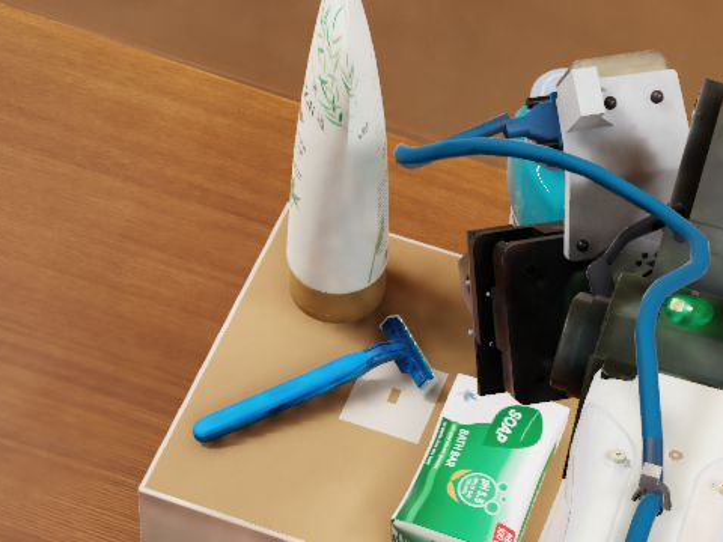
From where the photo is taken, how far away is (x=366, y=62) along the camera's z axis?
1.105 metres

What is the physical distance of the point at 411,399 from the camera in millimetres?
1213

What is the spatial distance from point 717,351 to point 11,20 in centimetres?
74.2

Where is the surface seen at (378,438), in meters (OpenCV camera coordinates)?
(0.008, 0.078, 1.198)

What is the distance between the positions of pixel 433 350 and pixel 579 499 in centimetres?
43.6

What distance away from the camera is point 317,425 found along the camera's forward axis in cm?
120.2

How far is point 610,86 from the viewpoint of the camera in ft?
3.339

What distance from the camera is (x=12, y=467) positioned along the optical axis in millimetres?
1307

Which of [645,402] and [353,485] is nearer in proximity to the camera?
[645,402]

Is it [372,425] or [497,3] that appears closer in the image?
[372,425]

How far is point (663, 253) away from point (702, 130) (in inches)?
2.03

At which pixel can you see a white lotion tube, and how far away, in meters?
[351, 155], 1.132 meters

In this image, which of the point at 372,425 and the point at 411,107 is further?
the point at 411,107

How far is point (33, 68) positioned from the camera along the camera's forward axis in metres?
1.477

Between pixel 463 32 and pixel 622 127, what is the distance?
366mm

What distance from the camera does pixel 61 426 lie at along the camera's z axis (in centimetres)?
132.3

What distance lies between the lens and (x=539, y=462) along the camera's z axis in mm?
1161

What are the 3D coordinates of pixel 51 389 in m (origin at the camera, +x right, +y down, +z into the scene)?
(-0.159, 0.061, 1.337)
